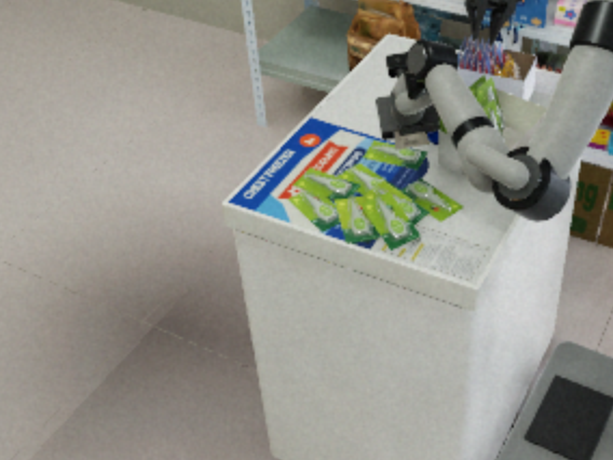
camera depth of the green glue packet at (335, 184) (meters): 1.63
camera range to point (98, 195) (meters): 3.01
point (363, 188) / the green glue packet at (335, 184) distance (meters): 0.05
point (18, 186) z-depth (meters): 3.08
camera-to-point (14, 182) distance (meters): 3.10
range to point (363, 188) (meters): 1.64
